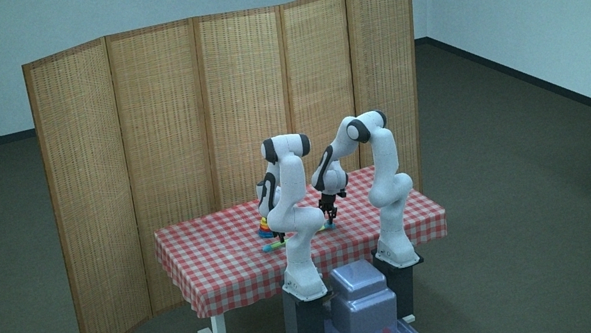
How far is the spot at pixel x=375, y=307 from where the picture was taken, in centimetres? 379 cm
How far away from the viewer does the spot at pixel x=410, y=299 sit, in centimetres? 412 cm
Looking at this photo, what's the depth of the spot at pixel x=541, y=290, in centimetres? 491 cm
